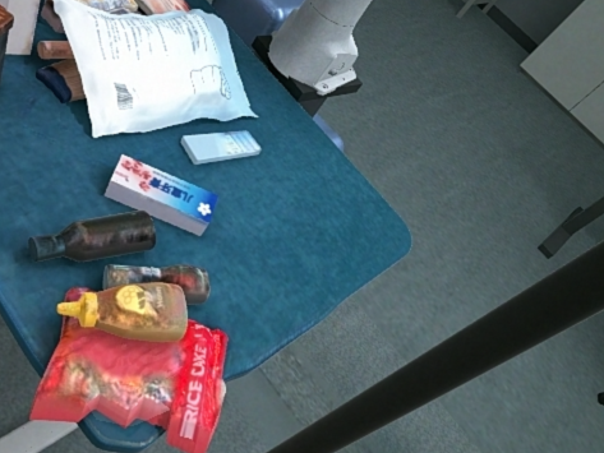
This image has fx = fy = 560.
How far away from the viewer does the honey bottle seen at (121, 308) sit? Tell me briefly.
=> About 61.4 centimetres.
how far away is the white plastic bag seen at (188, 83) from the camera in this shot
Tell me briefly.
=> Close to 92.1 centimetres.
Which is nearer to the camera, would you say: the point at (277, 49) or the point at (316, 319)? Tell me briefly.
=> That would be the point at (316, 319).
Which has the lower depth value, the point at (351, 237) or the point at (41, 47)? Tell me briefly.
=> The point at (41, 47), by the look of it.
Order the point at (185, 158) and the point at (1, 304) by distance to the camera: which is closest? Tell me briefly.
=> The point at (1, 304) sits closer.
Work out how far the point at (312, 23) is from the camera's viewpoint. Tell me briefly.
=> Roughly 109.3 centimetres.
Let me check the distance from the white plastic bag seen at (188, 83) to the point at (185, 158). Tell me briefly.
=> The distance is about 13.0 centimetres.
